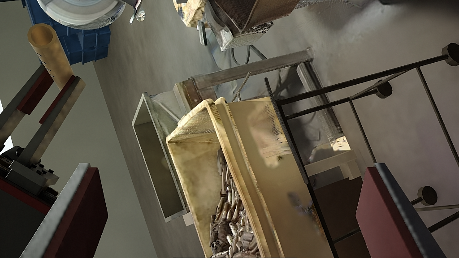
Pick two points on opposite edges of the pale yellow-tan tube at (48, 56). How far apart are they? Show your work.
Physical size: about 1.6 cm
Opposite edges: (41, 61), (62, 48)
Size in the image = sqrt((62 - 41)^2 + (61 - 48)^2) = 25 px
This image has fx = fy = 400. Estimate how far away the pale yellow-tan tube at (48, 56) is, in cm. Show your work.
Distance from the camera = focal length * physical size / size in the image = 400 * 1.6 / 25 = 25.6 cm
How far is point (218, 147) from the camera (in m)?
1.087
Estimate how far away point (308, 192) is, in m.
0.809
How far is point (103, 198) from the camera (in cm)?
14.2
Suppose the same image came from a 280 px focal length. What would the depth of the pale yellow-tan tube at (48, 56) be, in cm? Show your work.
Distance from the camera = focal length * physical size / size in the image = 280 * 1.6 / 25 = 17.9 cm
